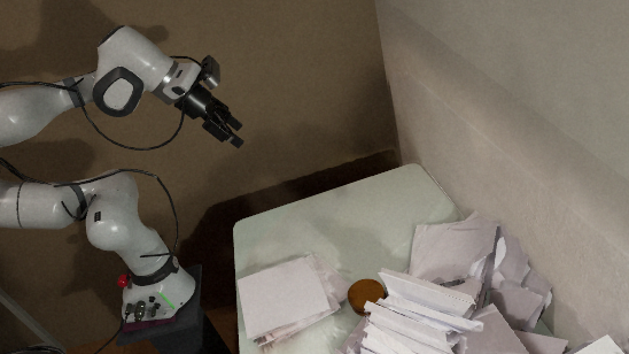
Which sits closer to the camera, the envelopes at pixel <496, 339> or the spot at pixel <400, 4>, in this frame?
=> envelopes at pixel <496, 339>
Which is farther out, the spot at pixel <226, 246> or the spot at pixel <133, 23>?
=> spot at pixel <226, 246>
I'd like the distance from the camera to the spot at pixel <589, 91>. (Unit: metres) Digits only.
=> 0.65
Looking at this photo, is the spot at pixel <243, 70> farther from the camera than the spot at pixel <125, 352>?
=> No
Guess how far the spot at pixel <194, 176> is from the lens. (Unit: metres) Digits only.
=> 1.79
Give an estimate of the distance between the envelopes at pixel <496, 339> and the spot at pixel <133, 23>. (Unit: metres) Digits only.
=> 1.33
